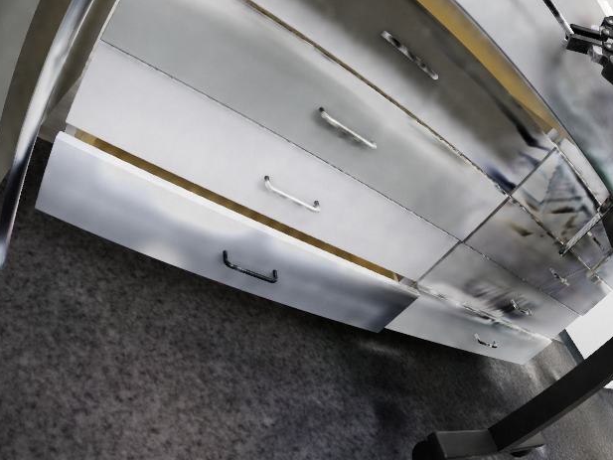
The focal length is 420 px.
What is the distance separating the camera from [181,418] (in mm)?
614

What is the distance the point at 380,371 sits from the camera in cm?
101.4

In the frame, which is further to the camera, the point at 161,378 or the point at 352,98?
the point at 161,378

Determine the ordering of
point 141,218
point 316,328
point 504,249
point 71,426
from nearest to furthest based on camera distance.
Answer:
point 71,426
point 141,218
point 504,249
point 316,328

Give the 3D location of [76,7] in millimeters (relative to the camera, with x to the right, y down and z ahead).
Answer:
(-270, -249, 383)

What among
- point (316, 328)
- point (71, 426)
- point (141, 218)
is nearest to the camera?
point (71, 426)

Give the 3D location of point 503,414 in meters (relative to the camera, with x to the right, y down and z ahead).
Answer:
(0.643, 0.628, 1.190)

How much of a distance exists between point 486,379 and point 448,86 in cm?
111.1

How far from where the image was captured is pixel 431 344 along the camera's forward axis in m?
1.267

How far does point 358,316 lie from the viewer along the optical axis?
0.884 m

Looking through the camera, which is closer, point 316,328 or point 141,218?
point 141,218

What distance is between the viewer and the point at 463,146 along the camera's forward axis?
2.226 feet

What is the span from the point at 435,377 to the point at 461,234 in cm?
53.6

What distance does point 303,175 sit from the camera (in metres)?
0.674

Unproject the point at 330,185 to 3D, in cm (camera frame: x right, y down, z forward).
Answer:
(4.0, -7.5, 69.6)

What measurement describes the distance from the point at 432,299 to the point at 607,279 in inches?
26.83

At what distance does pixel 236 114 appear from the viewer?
58.6 centimetres

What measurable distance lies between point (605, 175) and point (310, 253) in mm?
523

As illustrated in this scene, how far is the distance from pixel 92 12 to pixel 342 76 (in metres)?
0.683

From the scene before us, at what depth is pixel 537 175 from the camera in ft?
2.448

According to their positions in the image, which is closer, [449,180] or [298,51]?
[298,51]

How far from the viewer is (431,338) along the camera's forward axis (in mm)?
1054

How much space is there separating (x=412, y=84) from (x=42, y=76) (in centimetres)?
51.9
